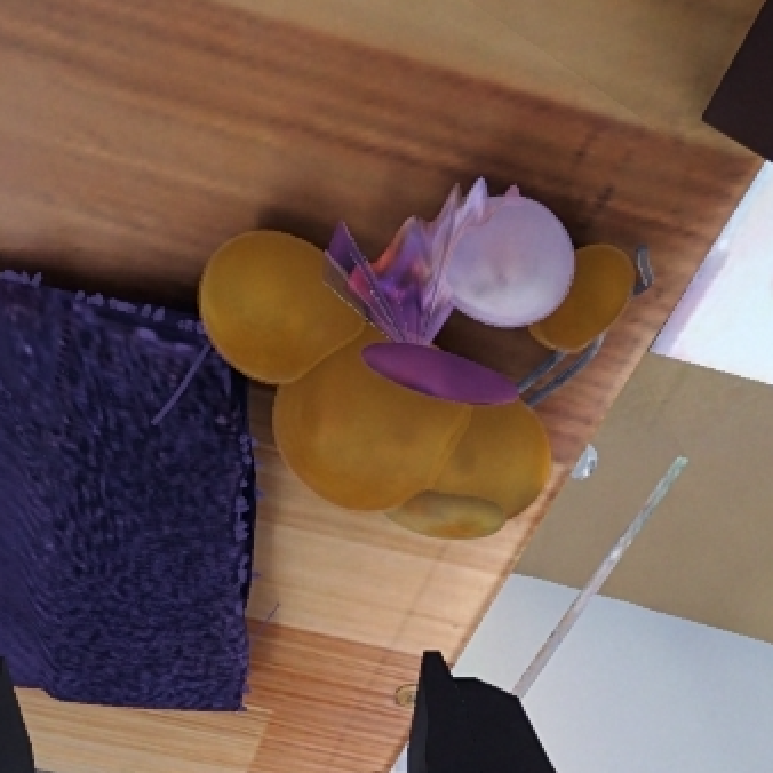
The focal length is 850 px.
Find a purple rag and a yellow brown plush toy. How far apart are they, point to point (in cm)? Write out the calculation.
Purple rag: pixel (101, 566), depth ≈ 16.3 cm
Yellow brown plush toy: pixel (399, 424), depth ≈ 12.7 cm
Gap across the image ≈ 5.8 cm
Depth gap = 16.3 − 12.7 = 3.6 cm
Total distance = √(gap across the image² + depth gap²) = √(5.8² + 3.6²) = 6.8 cm
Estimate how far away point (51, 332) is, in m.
0.138
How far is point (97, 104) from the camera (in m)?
0.125
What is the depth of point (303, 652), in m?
0.196
